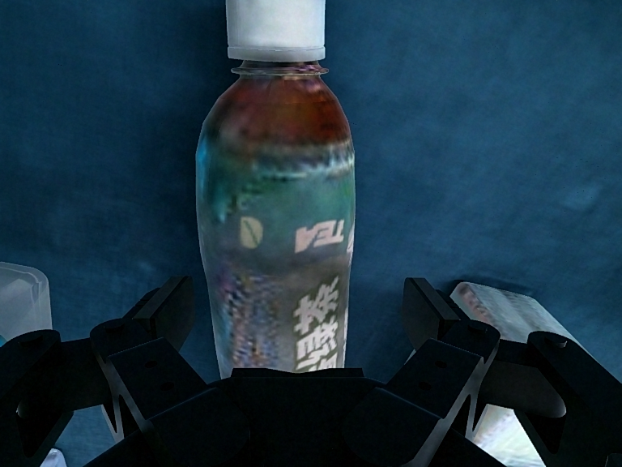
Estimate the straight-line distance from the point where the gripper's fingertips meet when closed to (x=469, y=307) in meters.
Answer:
0.090

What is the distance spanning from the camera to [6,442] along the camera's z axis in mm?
73

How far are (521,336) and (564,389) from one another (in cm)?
8.5

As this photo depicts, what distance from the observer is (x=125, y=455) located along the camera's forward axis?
2.38 inches

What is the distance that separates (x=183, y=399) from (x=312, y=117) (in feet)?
0.265

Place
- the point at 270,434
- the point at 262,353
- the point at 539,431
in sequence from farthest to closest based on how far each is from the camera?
the point at 262,353 → the point at 539,431 → the point at 270,434

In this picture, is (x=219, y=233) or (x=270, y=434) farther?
(x=219, y=233)

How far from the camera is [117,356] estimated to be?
0.077m

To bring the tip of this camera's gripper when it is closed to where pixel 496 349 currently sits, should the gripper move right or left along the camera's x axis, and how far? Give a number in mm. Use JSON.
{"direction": "right", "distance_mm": 55}

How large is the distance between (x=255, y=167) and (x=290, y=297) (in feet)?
0.160

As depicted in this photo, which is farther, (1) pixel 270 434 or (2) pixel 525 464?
(2) pixel 525 464

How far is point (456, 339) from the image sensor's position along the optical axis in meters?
0.096

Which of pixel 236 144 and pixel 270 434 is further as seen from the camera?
pixel 236 144

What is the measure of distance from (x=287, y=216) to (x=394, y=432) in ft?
0.231

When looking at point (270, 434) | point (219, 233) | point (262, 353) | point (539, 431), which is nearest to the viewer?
point (270, 434)

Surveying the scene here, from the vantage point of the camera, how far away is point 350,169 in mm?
120

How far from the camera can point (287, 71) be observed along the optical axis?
10.3cm

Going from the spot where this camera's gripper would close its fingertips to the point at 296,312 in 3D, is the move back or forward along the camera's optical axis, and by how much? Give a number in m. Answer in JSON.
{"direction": "back", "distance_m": 0.020}

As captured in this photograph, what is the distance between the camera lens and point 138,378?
0.232 feet

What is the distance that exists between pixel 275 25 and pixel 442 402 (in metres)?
0.101

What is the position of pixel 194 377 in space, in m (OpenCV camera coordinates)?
(-0.023, 0.029, 0.071)

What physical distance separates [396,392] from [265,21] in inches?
3.87

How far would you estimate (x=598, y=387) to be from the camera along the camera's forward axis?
0.256 feet

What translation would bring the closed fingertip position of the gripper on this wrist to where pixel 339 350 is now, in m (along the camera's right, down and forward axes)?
(0.017, 0.025, 0.000)

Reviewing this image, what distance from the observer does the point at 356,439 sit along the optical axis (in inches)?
2.13

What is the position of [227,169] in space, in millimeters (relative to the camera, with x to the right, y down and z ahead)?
(-25, -19, 108)

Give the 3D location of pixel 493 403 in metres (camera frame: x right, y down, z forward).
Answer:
(0.051, 0.047, 0.098)
